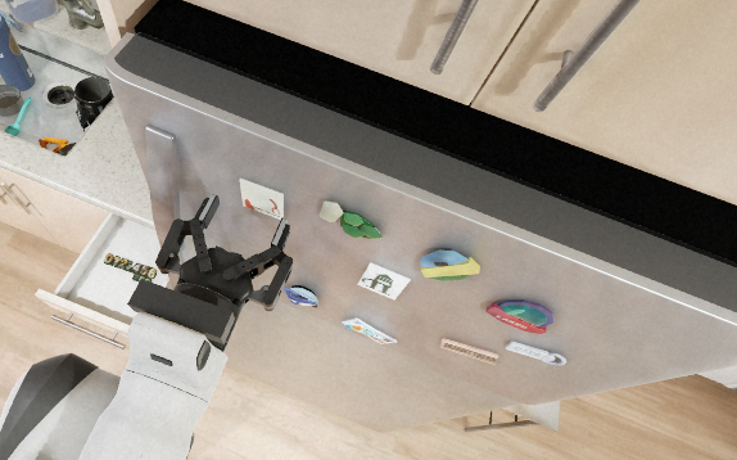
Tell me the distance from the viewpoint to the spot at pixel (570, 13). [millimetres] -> 347
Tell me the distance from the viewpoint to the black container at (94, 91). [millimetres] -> 1376
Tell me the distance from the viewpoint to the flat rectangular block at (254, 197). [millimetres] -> 550
